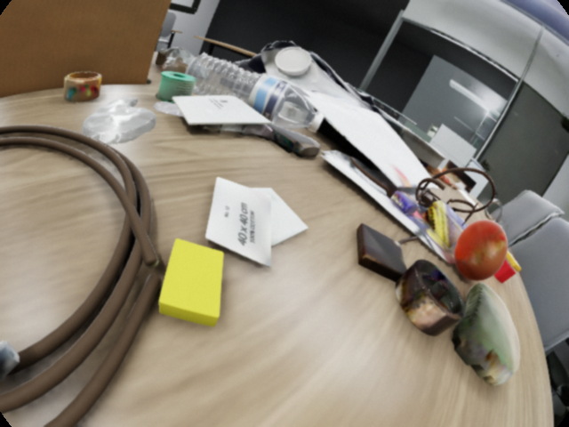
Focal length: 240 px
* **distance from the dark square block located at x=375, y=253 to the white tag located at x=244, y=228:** 4 inches
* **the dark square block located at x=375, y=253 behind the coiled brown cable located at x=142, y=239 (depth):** 3 inches
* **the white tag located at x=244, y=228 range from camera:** 5 inches
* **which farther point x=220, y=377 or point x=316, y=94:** Point x=316, y=94
